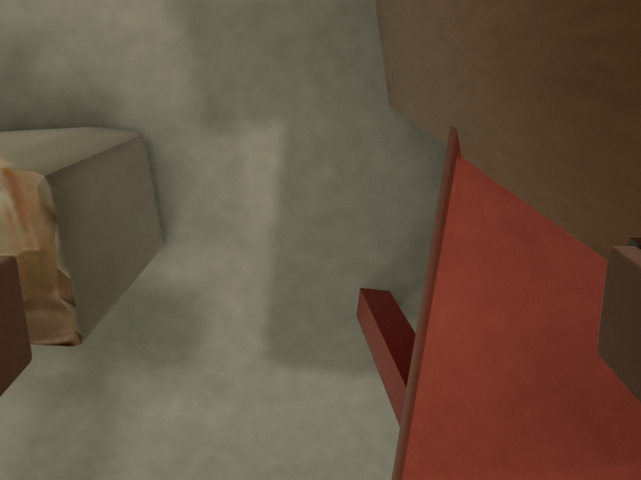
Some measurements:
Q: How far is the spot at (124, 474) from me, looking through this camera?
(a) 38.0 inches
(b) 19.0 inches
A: (a)
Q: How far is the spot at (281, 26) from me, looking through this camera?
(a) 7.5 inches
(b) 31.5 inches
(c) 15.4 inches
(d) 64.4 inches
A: (b)
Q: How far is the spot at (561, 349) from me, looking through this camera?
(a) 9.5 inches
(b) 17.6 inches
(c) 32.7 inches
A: (b)
